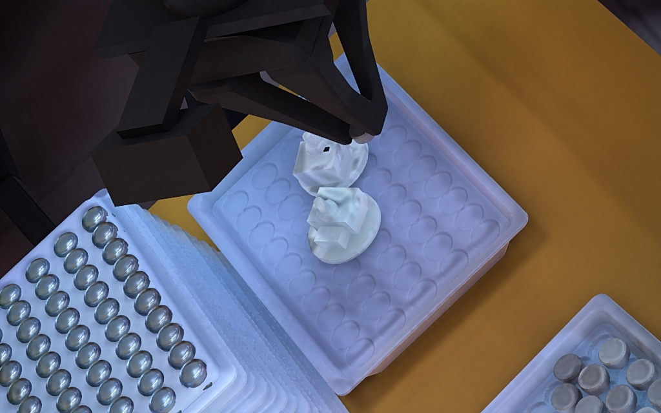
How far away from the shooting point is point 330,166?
1.022m

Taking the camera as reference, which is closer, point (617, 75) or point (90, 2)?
point (617, 75)

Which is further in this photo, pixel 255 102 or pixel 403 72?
pixel 403 72

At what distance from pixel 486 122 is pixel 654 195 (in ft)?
0.312

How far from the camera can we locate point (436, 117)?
104.6 cm

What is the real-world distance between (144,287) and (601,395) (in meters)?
0.185

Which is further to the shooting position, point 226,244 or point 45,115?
point 45,115

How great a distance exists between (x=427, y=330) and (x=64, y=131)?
108.8cm

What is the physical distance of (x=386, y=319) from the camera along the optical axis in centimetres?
98.2

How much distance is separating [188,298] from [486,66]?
16.8cm

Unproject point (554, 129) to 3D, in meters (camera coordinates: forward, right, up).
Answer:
(1.007, 0.089, 0.031)

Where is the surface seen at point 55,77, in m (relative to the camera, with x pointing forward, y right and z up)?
(2.084, -0.226, 0.106)

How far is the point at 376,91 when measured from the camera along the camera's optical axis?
979 millimetres

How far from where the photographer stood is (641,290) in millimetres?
940

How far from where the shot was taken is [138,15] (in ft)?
3.064

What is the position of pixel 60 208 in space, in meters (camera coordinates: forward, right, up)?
(1.992, -0.212, -0.002)

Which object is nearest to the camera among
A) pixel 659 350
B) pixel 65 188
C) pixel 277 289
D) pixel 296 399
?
pixel 659 350

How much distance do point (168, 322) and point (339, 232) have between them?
3.44 inches

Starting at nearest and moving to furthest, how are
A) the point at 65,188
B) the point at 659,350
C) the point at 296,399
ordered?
1. the point at 659,350
2. the point at 296,399
3. the point at 65,188

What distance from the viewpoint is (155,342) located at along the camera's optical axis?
95.6cm

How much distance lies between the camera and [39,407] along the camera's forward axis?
969 millimetres

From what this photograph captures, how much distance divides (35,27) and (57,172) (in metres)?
0.174

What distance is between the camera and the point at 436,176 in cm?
100.8
